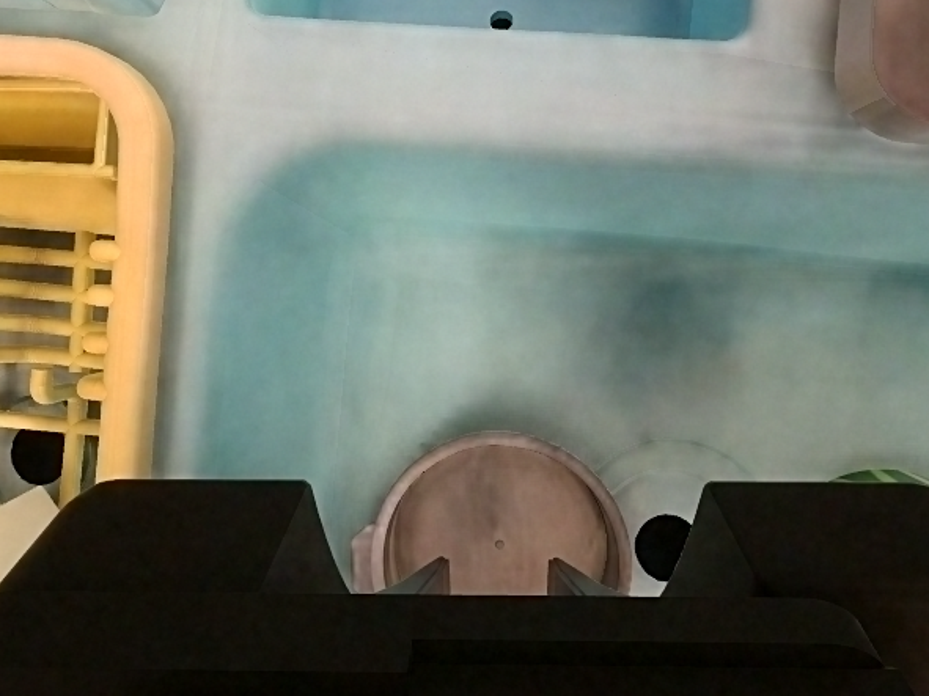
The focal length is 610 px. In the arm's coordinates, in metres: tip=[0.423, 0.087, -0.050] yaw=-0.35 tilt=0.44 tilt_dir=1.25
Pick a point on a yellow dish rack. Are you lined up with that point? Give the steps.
Yellow dish rack: pixel (35, 142)
Spot straight below the gripper: (498, 549)
Error right in the image: about -0.111 m
Error up in the image: about 0.106 m
Image right, in the arm's axes = (cos(yaw), sin(yaw)) = (cos(-0.35), sin(-0.35)) = (0.939, -0.343)
Image up, in the arm's axes = (-sin(yaw), cos(yaw)) = (0.343, 0.939)
Move = error right * image right + error up * image up = -0.111 * (0.939, -0.343) + 0.106 * (0.343, 0.939) = (-0.068, 0.138) m
Target = tip + move = (0.423, 0.087) + (-0.068, 0.138) = (0.355, 0.225) m
Length of the move = sqrt((-0.068)^2 + 0.138^2) = 0.154 m
Lined up (within 0.02 m)? 0.154 >= 0.02, so no
